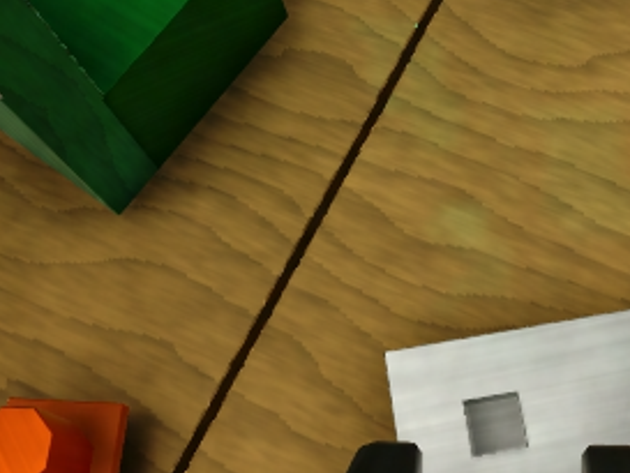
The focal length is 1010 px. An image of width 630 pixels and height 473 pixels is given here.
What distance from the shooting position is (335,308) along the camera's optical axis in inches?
5.79

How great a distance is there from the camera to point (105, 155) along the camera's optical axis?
14.6 cm

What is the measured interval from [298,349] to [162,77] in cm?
4.3

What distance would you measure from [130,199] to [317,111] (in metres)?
0.031

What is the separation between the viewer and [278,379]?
0.476 feet

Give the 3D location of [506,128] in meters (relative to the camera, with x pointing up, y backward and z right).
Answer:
(0.016, -0.152, 0.029)

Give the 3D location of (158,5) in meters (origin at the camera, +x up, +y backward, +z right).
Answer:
(0.032, -0.141, -0.021)

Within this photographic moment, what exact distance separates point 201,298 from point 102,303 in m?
0.015

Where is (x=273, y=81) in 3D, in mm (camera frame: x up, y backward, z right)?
(25, -161, -6)

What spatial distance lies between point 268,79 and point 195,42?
1.8 cm

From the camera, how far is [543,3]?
0.158 metres

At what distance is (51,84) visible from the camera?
0.128 meters

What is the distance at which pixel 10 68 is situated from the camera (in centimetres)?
12.0

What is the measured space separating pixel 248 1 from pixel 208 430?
63 millimetres

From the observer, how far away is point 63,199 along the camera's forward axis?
16.1cm

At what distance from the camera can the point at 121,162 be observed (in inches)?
5.90

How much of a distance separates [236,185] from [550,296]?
50 millimetres

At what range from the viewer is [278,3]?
16.0cm
